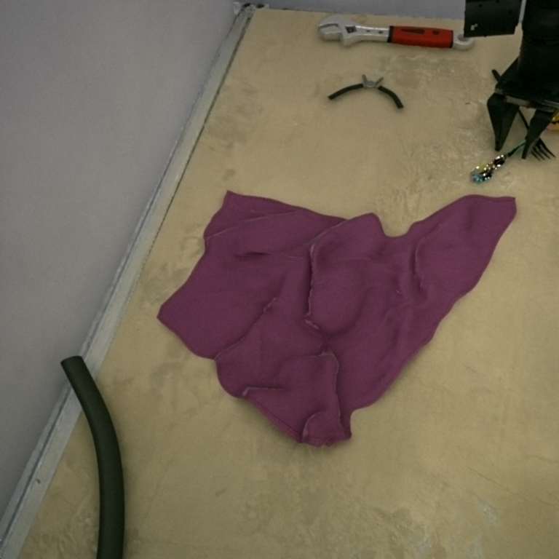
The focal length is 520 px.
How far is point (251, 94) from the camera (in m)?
0.83
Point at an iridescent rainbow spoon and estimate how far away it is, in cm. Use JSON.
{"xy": [479, 177], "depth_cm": 70.2}
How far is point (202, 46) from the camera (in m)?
0.86
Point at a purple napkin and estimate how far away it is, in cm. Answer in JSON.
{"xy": [299, 296], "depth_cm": 62.1}
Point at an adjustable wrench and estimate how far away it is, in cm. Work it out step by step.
Pixel: (336, 29)
Opposite edges: (318, 27), (469, 47)
Size in the image = sqrt((469 - 318)^2 + (47 - 27)^2) = 152 px
Actual size: about 25.0 cm
Distance = focal length * actual size / size in the image = 520 * 25.0 / 152 = 85.5 cm
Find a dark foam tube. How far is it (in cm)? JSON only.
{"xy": [109, 448], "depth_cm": 54.3}
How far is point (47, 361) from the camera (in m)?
0.59
